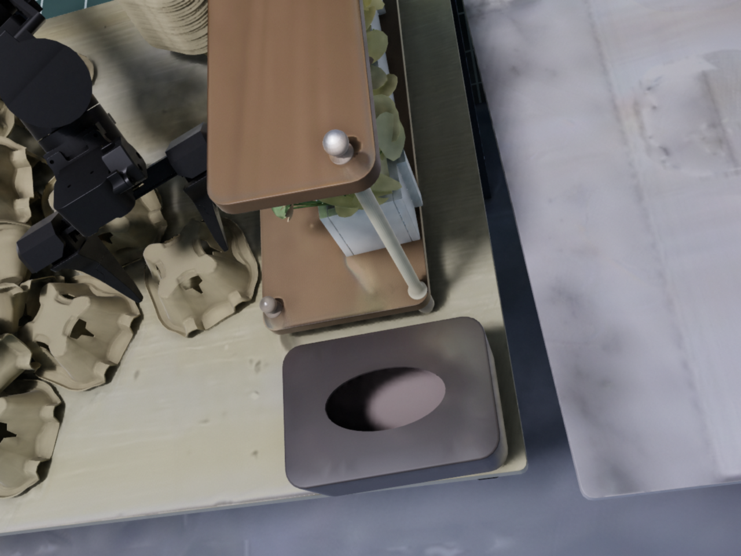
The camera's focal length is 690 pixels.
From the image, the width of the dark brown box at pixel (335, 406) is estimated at 161 mm.
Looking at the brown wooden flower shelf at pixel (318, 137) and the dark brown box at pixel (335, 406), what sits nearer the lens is the brown wooden flower shelf.
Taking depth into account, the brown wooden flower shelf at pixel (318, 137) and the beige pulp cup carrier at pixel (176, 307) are 292 mm apart.
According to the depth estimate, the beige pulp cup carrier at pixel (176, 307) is 625 mm from the camera.
